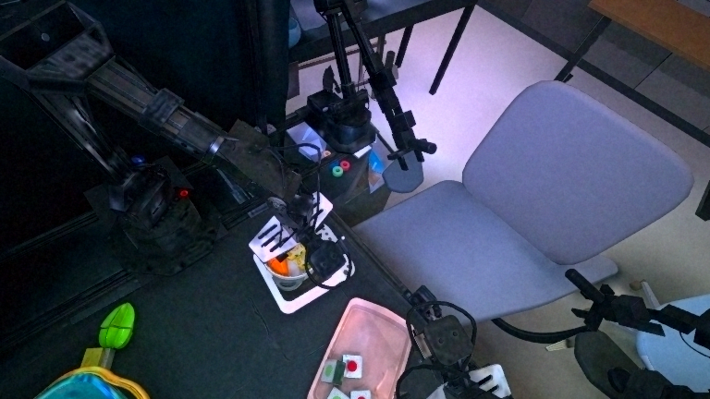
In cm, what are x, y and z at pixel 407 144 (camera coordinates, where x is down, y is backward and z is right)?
(-12.5, -73.6, 11.9)

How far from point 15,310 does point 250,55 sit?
65.1cm

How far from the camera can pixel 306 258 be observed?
491 millimetres

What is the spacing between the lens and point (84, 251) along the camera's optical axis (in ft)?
2.17

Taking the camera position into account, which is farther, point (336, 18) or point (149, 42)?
point (336, 18)

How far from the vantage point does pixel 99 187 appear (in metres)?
0.71

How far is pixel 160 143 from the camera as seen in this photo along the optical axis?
0.78 meters

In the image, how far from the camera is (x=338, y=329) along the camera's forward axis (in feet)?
2.12

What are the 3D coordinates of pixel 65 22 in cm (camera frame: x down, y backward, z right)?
(-18.8, -34.2, -30.7)

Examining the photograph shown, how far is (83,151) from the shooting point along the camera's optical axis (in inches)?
18.17

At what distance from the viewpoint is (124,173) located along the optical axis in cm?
51.8

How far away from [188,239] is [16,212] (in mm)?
329

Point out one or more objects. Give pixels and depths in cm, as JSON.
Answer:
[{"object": "green toy food", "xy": [119, 317], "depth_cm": 57.4}]

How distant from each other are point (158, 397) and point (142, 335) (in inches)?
4.46

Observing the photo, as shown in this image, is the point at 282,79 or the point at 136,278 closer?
the point at 136,278

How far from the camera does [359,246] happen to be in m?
0.77

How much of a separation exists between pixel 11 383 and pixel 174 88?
57.7 cm

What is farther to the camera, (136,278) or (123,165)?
(136,278)
